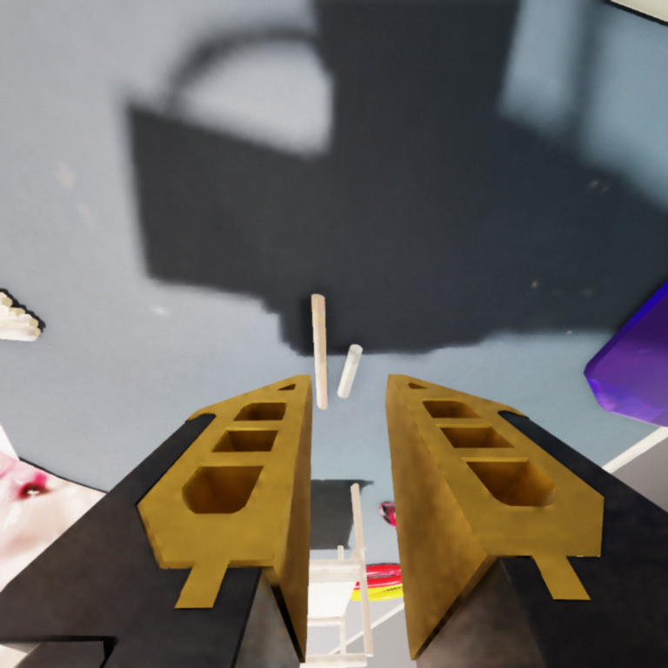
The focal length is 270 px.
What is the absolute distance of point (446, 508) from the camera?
0.131 ft

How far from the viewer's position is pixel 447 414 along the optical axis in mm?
71

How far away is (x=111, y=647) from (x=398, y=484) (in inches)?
2.49

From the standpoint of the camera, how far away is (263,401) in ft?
0.222

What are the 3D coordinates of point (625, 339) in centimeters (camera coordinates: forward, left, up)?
(14.3, -15.5, -0.3)

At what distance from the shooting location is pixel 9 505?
17.7cm

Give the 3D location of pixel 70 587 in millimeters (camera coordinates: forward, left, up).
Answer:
(27, 26, -25)

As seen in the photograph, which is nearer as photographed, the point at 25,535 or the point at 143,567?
the point at 143,567

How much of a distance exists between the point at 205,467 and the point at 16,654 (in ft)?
0.893

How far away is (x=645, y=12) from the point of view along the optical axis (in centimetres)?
7.7

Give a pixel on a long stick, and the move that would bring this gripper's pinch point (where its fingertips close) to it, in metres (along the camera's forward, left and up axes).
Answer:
(317, 349), offset (0.044, 0.013, 0.009)

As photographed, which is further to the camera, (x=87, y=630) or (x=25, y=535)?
(x=25, y=535)

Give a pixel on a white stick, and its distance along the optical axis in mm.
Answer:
(357, 352), 137 mm

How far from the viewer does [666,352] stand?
0.147 metres

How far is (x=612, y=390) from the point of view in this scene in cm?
16.4

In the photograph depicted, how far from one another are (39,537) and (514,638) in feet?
0.944

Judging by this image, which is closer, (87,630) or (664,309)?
(87,630)

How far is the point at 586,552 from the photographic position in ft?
0.097

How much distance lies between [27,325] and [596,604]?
0.636 feet
